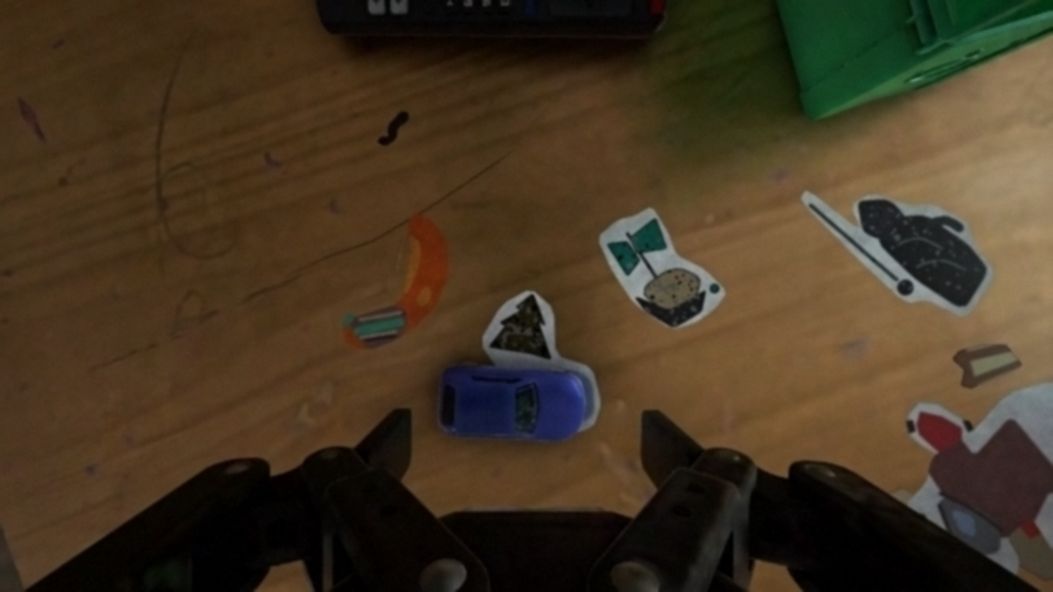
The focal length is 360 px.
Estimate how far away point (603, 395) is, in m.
0.17
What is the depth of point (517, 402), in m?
0.15
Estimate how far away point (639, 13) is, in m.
0.15
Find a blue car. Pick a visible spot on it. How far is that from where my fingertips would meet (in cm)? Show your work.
Where the fingertips would meet: pixel (529, 418), depth ≈ 14.6 cm
Blue car: pixel (475, 406), depth ≈ 15.2 cm
Forward = object depth − fingertip depth = 15.2 − 14.6 = 0.6 cm
Right of the fingertips ≈ -2.3 cm
Down from the fingertips ≈ -0.3 cm
Total distance = √(forward² + right² + down²) = √(0.6² + (-2.3)² + (-0.3)²) = 2.4 cm
